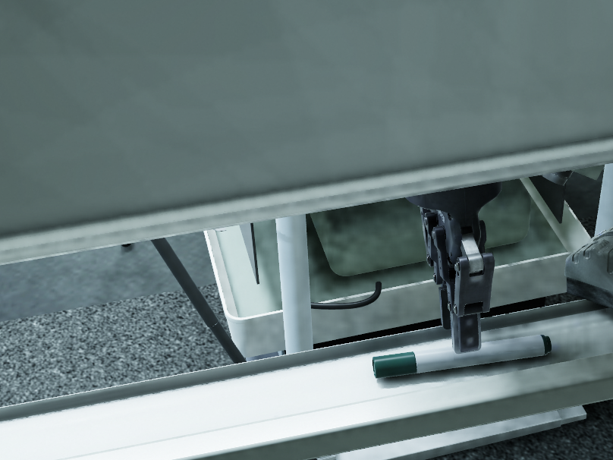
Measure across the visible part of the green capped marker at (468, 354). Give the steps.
Real span: about 11.0 cm
Edges: (416, 362), (551, 343)
Span in pixels = sqrt((551 - 416)^2 + (362 - 343)^2) = 136 px
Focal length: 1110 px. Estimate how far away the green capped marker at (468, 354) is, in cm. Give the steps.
Distance from the camera = focal length * real span / span in pixels = 1110 * 11.0 / 136 = 89.8 cm
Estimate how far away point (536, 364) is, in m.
0.889
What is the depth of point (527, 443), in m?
1.663
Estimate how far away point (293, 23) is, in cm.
62.8
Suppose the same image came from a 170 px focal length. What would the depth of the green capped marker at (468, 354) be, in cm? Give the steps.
Distance from the camera = focal length * real span / span in pixels = 170 * 11.0 / 136 = 13.8 cm
